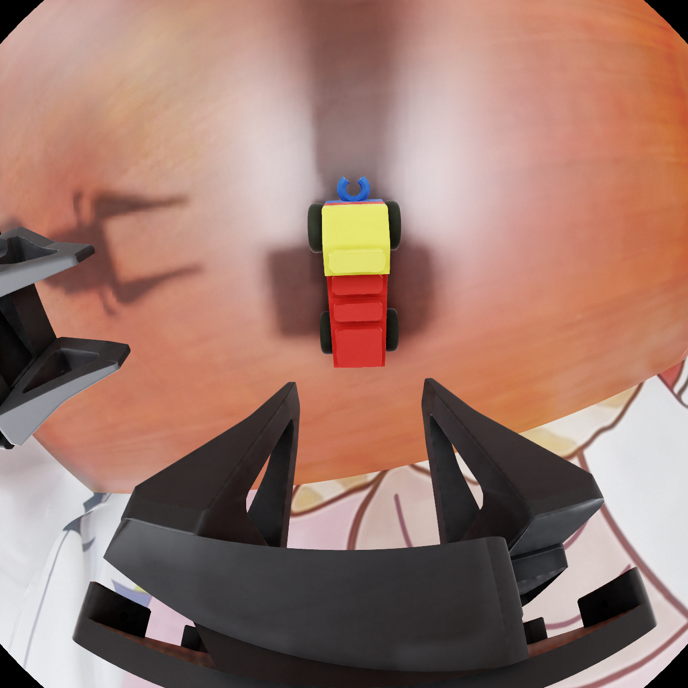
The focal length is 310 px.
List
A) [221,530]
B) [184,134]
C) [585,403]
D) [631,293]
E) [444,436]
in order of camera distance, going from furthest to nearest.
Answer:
[585,403] → [631,293] → [184,134] → [444,436] → [221,530]

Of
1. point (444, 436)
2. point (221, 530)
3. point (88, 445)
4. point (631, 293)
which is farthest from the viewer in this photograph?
point (88, 445)

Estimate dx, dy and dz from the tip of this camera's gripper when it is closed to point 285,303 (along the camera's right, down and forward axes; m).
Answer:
(-0.046, -0.046, 0.088)

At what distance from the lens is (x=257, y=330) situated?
22.1 centimetres

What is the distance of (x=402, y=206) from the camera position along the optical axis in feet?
0.56

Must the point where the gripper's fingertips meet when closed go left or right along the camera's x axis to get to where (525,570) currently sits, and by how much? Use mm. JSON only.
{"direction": "right", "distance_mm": 33}

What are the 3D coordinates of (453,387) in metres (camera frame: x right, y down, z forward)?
(0.091, 0.036, 0.248)

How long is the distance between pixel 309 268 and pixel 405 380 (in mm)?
115

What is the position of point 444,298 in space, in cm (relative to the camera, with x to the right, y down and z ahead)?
(6.8, -3.1, 20.4)

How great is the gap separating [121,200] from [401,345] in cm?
22.8

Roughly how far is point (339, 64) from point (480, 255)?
146mm

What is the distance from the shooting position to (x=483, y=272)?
0.632 ft

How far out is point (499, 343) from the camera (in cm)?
22.4

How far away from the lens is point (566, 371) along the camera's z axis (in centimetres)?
23.9

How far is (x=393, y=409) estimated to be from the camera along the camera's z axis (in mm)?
263

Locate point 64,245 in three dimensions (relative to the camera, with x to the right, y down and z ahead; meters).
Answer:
(-0.109, -0.038, 0.084)

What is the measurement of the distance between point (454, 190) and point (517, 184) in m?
0.04

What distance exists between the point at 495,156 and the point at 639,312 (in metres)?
0.21

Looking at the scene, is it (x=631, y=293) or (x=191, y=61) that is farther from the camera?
(x=631, y=293)

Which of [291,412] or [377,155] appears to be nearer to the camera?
[291,412]

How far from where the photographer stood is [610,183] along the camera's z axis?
14.6cm

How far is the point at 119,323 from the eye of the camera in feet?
0.72

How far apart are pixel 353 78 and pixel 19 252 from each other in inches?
7.56

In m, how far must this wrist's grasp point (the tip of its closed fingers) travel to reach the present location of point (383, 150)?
0.13

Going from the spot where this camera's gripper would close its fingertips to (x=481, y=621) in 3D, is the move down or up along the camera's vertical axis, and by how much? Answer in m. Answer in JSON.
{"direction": "down", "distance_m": 0.019}

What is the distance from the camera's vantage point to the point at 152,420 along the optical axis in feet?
0.93

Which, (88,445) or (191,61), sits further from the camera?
(88,445)
